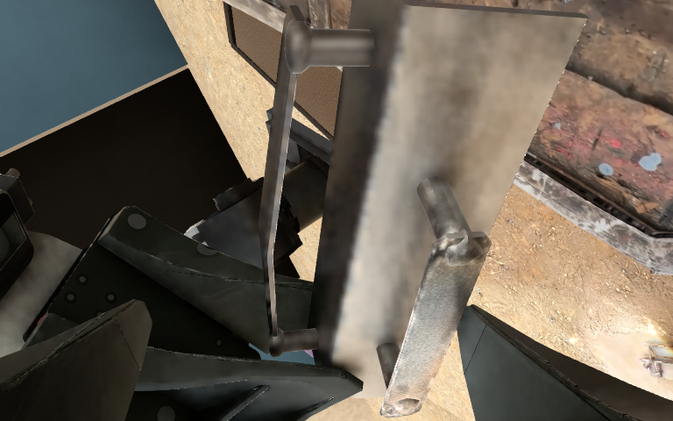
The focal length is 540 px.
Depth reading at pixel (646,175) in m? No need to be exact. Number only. 0.31
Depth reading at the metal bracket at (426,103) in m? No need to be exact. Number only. 0.12
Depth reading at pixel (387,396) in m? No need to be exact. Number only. 0.17
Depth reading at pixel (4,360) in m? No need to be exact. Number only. 0.10
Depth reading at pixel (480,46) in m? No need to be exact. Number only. 0.11
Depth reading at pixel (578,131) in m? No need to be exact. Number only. 0.33
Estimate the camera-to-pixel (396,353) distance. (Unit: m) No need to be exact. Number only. 0.19
